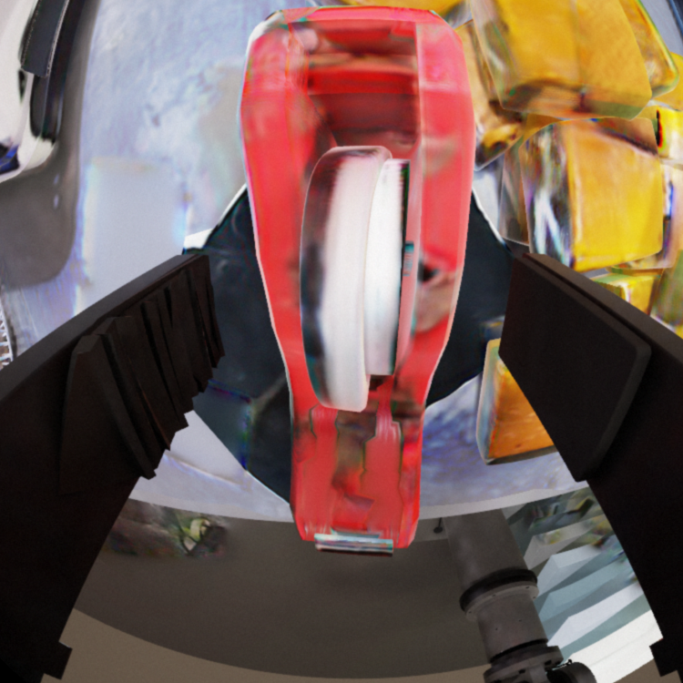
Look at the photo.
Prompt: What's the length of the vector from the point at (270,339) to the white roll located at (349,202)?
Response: approx. 14.6 cm

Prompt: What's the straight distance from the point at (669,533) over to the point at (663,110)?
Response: approx. 21.6 cm

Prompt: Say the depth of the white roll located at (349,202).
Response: approx. 7.7 cm

